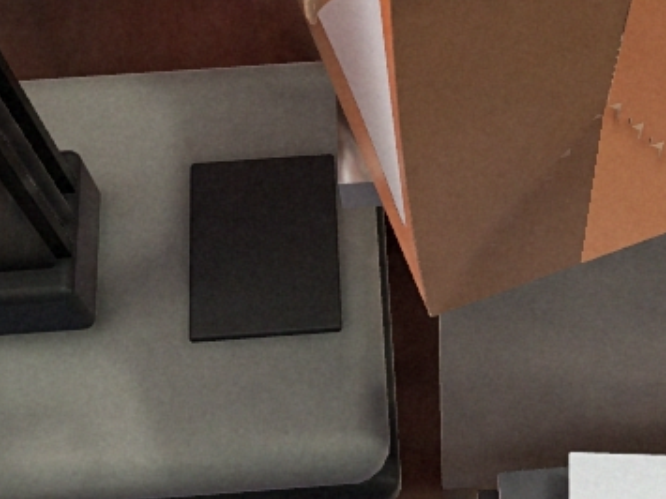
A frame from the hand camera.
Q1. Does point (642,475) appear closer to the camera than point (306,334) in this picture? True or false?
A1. True.

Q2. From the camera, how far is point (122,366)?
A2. Point (122,366) sits about 1143 mm away.

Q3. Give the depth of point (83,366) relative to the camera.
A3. The depth is 1147 mm.

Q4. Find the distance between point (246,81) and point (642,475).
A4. Looks like 604 mm.

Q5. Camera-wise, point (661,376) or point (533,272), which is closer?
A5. Point (533,272), it seems.

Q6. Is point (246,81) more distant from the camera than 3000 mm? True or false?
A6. False.

